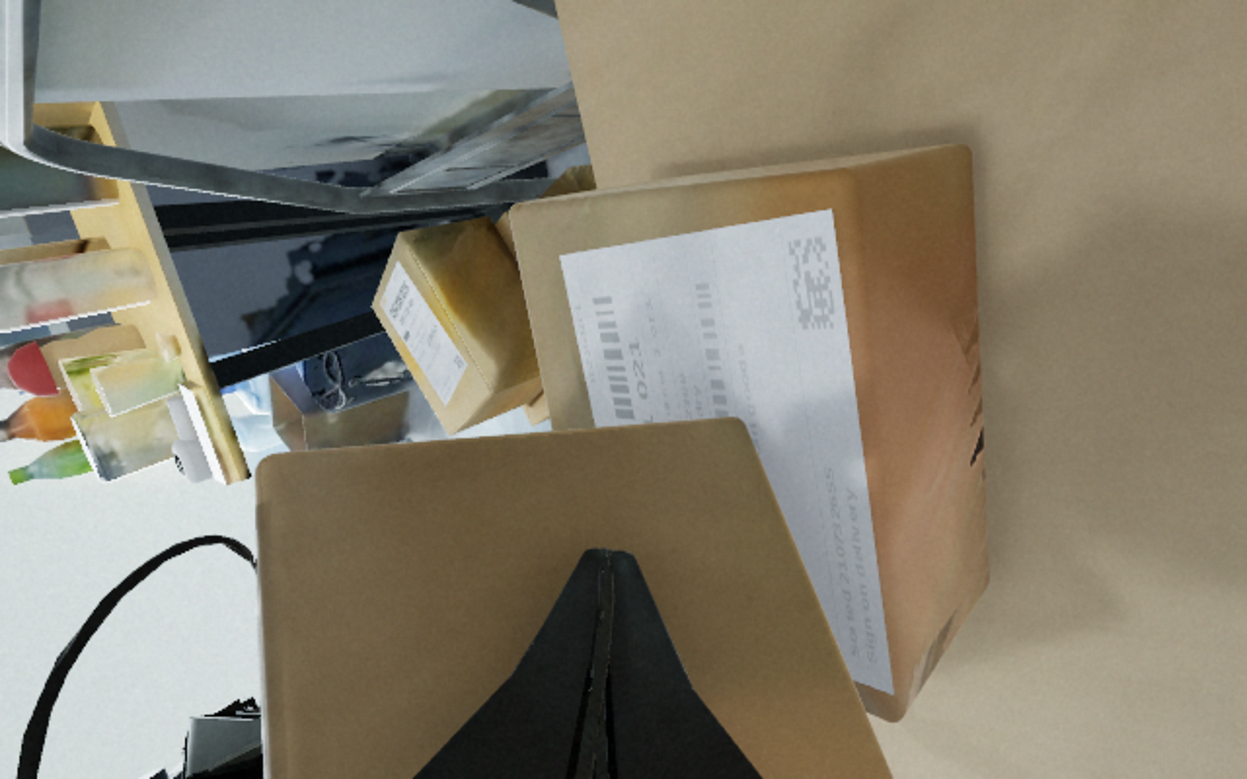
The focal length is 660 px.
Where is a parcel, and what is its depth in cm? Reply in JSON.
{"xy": [466, 335], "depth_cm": 57.3}
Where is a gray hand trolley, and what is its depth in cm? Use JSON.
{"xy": [495, 143], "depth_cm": 55.7}
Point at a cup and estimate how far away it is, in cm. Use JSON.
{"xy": [117, 380], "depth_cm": 90.2}
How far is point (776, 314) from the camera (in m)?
0.125
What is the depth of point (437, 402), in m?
0.636
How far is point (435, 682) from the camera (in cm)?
8.6
